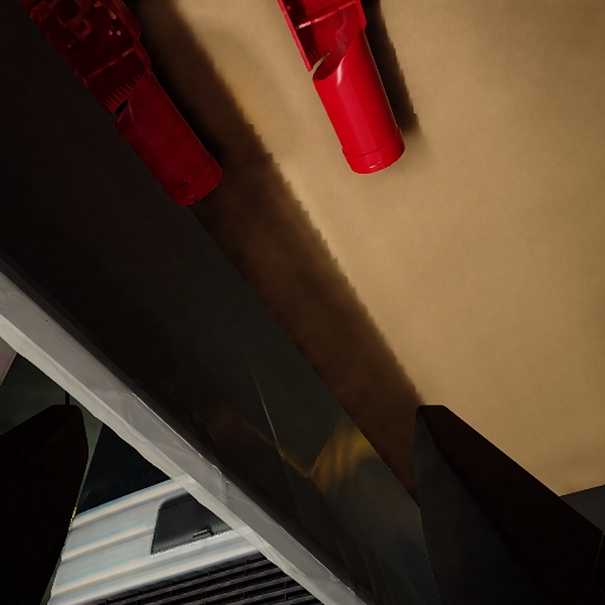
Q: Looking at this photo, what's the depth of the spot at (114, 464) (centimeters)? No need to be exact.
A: Around 98 centimetres.
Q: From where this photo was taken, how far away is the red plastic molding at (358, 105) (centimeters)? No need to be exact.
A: Around 24 centimetres.
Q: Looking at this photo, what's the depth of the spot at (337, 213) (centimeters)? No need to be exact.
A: Around 31 centimetres.
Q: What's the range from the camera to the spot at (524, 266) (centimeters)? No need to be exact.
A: Around 33 centimetres.
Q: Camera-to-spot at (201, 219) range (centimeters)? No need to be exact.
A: Around 31 centimetres.
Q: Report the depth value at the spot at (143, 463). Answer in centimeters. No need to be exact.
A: Around 94 centimetres.
